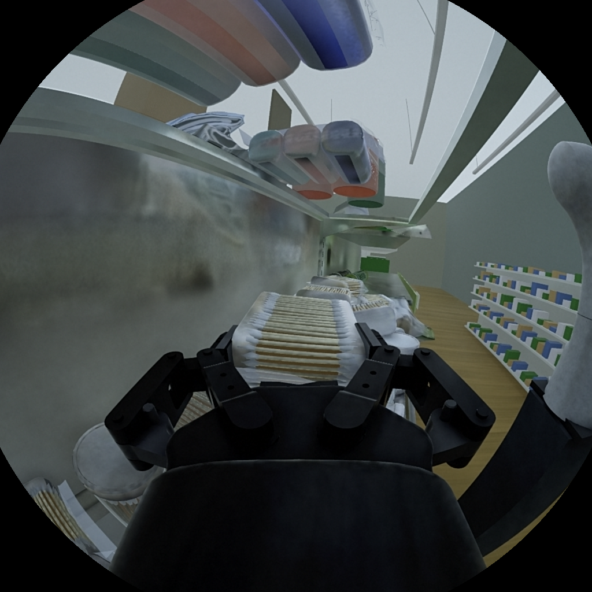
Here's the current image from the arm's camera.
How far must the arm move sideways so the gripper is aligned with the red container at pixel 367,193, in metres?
Right: 0.105 m

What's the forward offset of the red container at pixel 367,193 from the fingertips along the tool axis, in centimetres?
Approx. 20.9 cm

